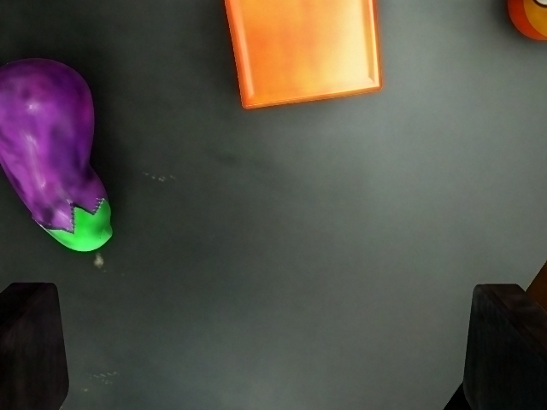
The spot at (126, 99) is how far from the camera?
[A] 32.4 inches
[B] 8.7 inches
[C] 16.8 inches
=> B
Say the depth of the purple toy eggplant @ (50, 165).
[A] 5.2 inches
[B] 7.7 inches
[C] 3.5 inches
[D] 11.3 inches
=> B
What depth does the camera see the spot at (360, 32) at?
[A] 11.8 inches
[B] 20.7 inches
[C] 3.8 inches
[D] 6.7 inches
=> D
Which one is farther, camera-wise: the spot at (76, 47) or the spot at (368, 318)?
[A] the spot at (368, 318)
[B] the spot at (76, 47)
=> A
Work out which of the spot at (484, 300) and the spot at (421, 397) is closer to the camera.
[A] the spot at (484, 300)
[B] the spot at (421, 397)
=> A
Report the depth value at the spot at (374, 265).
[A] 4.6 inches
[B] 9.5 inches
=> B
